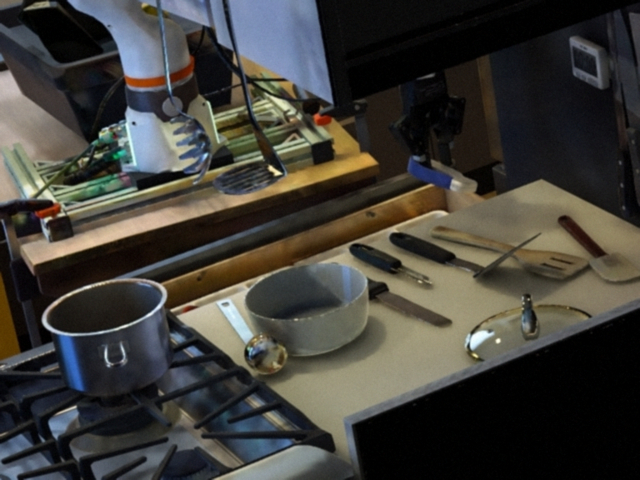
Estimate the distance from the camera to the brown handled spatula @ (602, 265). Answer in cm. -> Its depth is about 321 cm.
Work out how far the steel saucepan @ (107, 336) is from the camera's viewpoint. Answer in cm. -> Approximately 296 cm.
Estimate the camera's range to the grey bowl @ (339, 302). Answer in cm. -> About 323 cm from the camera.
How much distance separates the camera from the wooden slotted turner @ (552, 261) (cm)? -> The depth is 324 cm.
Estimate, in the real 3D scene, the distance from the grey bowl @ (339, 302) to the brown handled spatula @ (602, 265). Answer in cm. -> I'd say 38 cm.
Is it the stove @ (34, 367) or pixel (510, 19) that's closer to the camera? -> Closer: pixel (510, 19)
